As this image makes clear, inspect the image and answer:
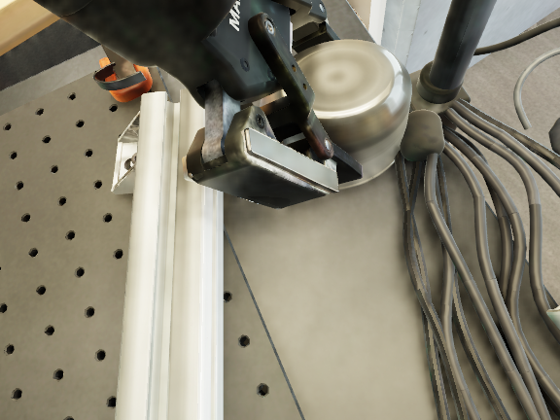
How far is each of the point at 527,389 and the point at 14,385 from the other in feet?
0.862

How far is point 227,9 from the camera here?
128 millimetres

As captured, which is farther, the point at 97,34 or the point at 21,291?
the point at 21,291

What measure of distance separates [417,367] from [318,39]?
0.590ft

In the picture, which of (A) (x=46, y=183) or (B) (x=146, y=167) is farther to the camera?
(A) (x=46, y=183)

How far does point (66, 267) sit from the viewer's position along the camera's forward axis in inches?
9.61

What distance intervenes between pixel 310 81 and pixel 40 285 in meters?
0.195

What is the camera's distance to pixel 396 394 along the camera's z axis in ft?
0.695

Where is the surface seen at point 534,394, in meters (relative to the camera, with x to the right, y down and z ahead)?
(0.116, 0.084, 0.195)

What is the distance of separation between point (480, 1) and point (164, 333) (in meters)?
0.208

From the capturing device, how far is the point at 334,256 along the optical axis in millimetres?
239

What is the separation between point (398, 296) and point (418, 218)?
4.6 centimetres

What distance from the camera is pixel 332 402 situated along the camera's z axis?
0.701 ft

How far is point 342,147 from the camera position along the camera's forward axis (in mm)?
211

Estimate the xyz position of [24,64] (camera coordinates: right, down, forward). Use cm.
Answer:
(-84.0, -47.8, 133.5)

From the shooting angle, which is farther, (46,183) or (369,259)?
(46,183)

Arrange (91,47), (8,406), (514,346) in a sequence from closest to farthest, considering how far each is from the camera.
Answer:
(514,346) → (8,406) → (91,47)

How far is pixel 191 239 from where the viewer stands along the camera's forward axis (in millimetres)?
199

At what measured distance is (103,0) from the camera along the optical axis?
0.375 ft

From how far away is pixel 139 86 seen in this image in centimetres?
27.2

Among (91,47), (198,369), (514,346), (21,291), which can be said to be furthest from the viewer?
(91,47)

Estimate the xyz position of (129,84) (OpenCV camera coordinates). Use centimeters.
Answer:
(-9.8, -8.2, 26.7)

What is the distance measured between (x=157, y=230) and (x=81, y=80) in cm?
15.9
